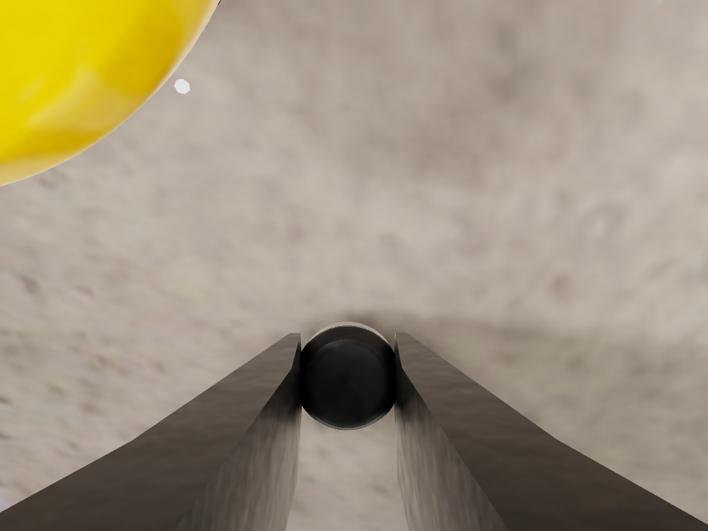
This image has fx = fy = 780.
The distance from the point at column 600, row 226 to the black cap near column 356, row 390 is 0.042 m.
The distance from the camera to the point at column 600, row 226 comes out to 0.111 m.
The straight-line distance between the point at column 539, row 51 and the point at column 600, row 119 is 0.013 m.
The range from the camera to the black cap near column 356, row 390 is 0.106 m.
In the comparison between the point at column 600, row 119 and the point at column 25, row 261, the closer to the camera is the point at column 600, row 119.
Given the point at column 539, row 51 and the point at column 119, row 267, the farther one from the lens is the point at column 119, row 267.
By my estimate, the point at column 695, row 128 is 0.101 m from the camera.
